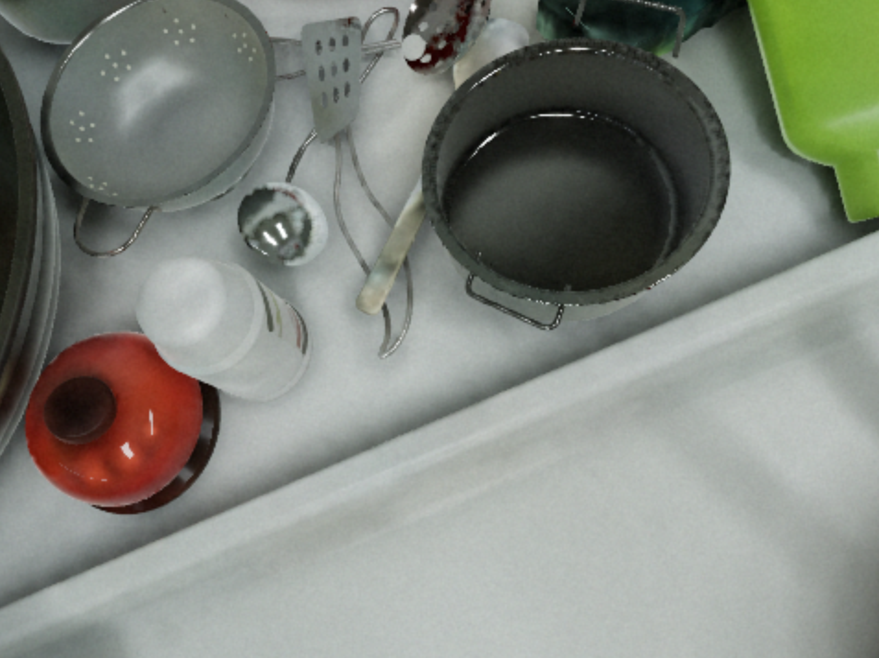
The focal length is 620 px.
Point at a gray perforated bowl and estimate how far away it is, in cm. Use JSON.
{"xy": [192, 78], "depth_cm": 27.5}
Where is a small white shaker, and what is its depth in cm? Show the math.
Position in the image: (188, 293)
Edge pixels: (191, 375), (255, 279)
Span in the image = sqrt((255 - 191)^2 + (375 - 279)^2) = 115 px
Physical span ≈ 3.6 cm
Distance = focal length * physical span / span in the image = 620 * 3.6 / 115 = 19.4 cm
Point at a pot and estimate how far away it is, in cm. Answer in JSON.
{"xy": [586, 148], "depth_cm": 23.9}
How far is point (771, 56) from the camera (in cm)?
20.9
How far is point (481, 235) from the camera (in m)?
0.239
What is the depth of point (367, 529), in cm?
21.6
